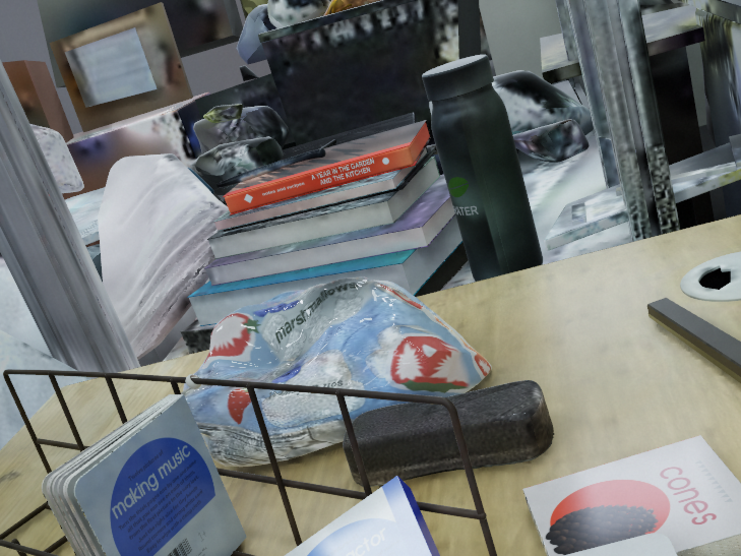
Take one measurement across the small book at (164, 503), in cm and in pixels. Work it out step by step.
Real span ≈ 9.2 cm
Opposite edges: (74, 552), (219, 474)
Span in the image = √((219 − 74)² + (552 − 474)²) = 165 px
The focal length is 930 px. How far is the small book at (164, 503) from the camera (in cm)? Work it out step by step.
Distance from the camera = focal length × real span / span in the image = 930 × 9.2 / 165 = 51.9 cm
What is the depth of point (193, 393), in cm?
62.6
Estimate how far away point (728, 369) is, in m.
0.560
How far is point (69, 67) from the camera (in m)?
2.085
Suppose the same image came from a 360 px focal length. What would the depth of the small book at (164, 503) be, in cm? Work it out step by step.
Distance from the camera = focal length × real span / span in the image = 360 × 9.2 / 165 = 20.1 cm
